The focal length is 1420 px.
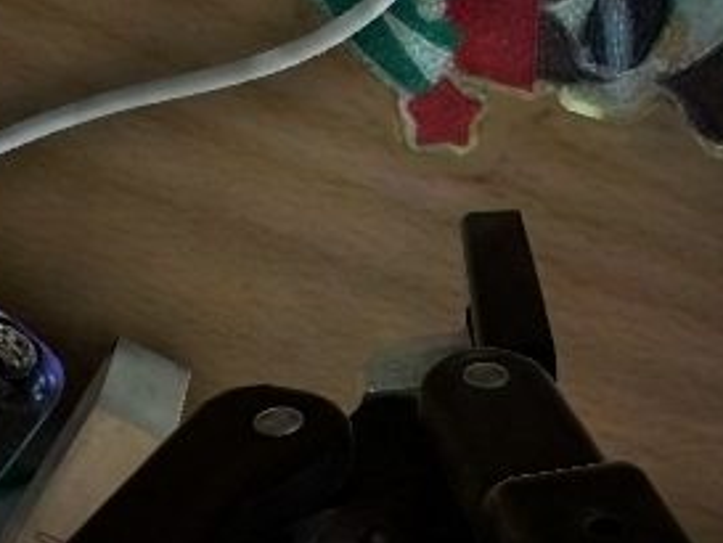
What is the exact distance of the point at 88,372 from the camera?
0.263m

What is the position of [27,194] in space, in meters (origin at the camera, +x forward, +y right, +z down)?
(0.248, -0.058, -0.013)

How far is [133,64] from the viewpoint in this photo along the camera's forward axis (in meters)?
0.238

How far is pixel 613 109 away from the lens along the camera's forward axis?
0.788 feet

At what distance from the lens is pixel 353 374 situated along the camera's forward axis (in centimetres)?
26.3

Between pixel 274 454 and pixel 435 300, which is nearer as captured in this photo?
pixel 274 454

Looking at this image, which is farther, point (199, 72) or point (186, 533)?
point (199, 72)

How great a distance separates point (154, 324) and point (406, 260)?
4.7cm

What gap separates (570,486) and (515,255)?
0.181 ft

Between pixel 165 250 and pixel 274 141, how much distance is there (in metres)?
0.028

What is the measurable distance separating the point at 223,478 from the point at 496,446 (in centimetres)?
2.2

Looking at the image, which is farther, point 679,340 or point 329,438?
point 679,340

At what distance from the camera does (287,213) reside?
24.9 centimetres

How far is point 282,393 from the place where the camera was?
0.123 meters

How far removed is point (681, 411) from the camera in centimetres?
26.5

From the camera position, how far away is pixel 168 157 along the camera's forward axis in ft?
0.804

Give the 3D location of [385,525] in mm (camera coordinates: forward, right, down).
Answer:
(121, 2, 22)
